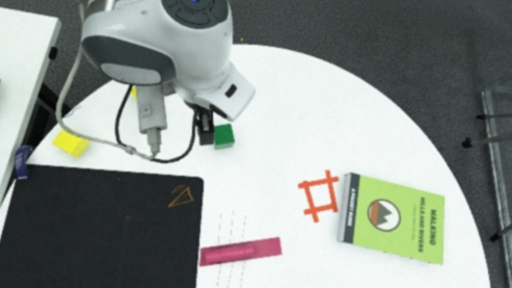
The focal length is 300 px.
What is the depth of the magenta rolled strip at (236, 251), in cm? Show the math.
Real size ≈ 19.5 cm
Edges: (199, 258), (280, 244)
Size in pixels = √((280 - 199)² + (258 - 244)²) = 82 px
Depth = focal length · real size / size in pixels = 300 · 19.5 / 82 = 71.3 cm
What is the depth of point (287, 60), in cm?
88.0
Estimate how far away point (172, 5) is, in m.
0.31
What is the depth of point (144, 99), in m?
0.46
